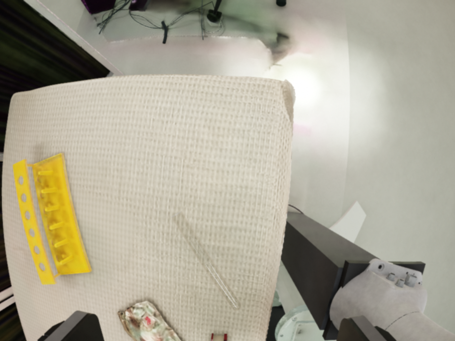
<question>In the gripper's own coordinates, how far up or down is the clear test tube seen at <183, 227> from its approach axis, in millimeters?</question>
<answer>31 down</answer>
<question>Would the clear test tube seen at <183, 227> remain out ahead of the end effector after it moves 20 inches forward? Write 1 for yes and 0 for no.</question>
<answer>0</answer>
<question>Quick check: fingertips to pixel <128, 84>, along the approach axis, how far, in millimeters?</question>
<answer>325</answer>
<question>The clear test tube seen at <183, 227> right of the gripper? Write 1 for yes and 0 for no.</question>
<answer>0</answer>
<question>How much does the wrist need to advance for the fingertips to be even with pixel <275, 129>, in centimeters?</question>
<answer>32.2</answer>
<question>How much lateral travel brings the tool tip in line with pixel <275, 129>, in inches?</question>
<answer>3.1 right</answer>
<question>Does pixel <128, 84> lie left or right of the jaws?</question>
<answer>left</answer>
